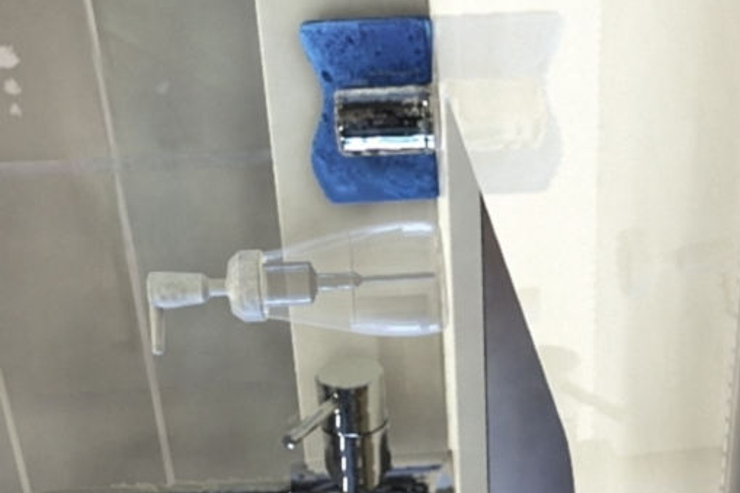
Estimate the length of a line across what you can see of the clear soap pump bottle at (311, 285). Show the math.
Actual span ≈ 18.4 cm
Edges: (148, 299), (445, 274)
Span in pixels = √((445 − 148)² + (299 − 274)²) = 298 px
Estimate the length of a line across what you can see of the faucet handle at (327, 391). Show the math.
Actual span ≈ 4.9 cm
Edges: (324, 363), (333, 436)
Span in pixels = √((333 − 324)² + (436 − 363)²) = 74 px
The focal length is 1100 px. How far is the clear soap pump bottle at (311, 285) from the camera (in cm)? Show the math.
Depth = focal length × actual span / span in pixels = 1100 × 18.4 / 298 = 67.9 cm
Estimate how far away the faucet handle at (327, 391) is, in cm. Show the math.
Depth = focal length × actual span / span in pixels = 1100 × 4.9 / 74 = 72.8 cm
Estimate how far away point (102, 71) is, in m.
0.68
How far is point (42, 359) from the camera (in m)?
0.76
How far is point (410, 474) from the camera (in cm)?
73.9
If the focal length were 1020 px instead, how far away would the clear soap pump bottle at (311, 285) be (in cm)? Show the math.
Depth = focal length × actual span / span in pixels = 1020 × 18.4 / 298 = 63.0 cm
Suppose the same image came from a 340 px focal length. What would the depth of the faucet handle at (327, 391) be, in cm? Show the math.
Depth = focal length × actual span / span in pixels = 340 × 4.9 / 74 = 22.5 cm
